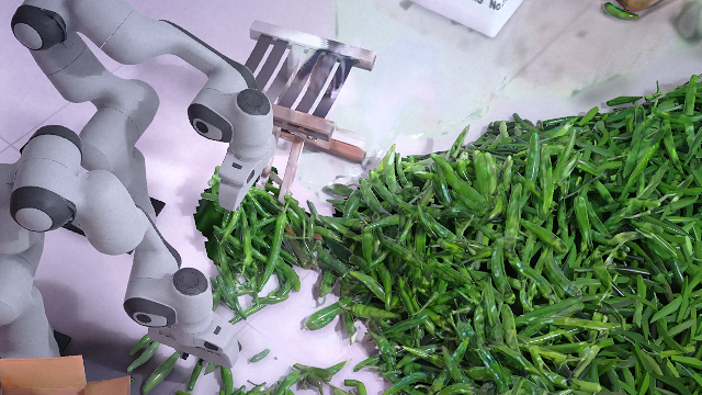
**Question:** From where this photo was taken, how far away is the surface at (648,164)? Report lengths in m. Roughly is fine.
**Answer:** around 3.4 m

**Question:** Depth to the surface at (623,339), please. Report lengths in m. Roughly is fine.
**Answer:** around 3.1 m

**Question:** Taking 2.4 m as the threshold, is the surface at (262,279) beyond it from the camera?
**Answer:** yes

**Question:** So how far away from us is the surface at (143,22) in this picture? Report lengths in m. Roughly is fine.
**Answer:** around 2.9 m

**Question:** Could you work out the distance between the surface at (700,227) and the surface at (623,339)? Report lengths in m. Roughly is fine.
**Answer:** around 0.4 m

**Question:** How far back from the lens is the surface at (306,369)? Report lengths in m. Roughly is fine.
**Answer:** around 3.1 m

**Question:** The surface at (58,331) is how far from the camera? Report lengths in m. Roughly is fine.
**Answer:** around 3.2 m

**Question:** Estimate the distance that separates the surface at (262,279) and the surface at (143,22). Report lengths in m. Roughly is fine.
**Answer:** around 0.7 m

